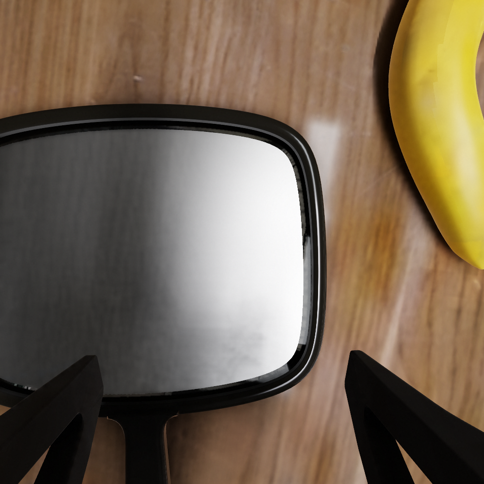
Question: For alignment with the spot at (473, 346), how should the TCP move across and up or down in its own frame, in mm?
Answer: right 132, down 57

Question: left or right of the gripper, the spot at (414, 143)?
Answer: right

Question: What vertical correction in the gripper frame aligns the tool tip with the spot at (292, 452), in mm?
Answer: down 108

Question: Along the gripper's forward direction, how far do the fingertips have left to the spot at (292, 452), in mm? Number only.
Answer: 46

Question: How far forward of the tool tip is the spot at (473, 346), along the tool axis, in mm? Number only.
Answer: 68

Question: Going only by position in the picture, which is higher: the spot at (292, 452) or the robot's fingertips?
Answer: the robot's fingertips

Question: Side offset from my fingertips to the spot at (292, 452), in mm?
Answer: right 34

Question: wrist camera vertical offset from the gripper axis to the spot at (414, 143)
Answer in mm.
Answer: up 47

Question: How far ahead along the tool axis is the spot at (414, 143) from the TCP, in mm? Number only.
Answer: 85

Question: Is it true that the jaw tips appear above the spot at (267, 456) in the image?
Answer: yes

